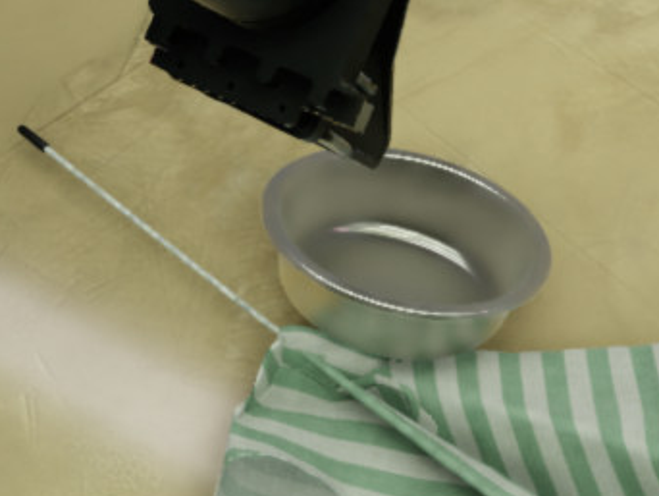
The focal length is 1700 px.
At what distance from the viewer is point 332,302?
0.64 m

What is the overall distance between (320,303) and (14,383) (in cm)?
13.0

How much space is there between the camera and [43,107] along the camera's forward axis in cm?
76.2

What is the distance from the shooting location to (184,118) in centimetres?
76.3

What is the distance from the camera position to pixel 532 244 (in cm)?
68.4

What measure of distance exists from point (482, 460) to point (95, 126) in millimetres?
236

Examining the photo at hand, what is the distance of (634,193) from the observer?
2.475 feet

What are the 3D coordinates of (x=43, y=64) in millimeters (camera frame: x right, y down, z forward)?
(-129, -83, 776)

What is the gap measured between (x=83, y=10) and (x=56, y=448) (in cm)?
23.0

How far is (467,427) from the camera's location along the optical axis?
0.65 meters

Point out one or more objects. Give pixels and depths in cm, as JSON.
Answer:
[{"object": "silver metal bowl", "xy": [411, 271], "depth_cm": 71.0}]

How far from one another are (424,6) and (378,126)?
240 mm

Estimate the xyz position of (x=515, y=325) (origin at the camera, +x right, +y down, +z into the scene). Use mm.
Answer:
(78, 32, 710)

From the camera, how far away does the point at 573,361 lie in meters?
0.67

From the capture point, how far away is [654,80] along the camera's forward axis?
794 millimetres
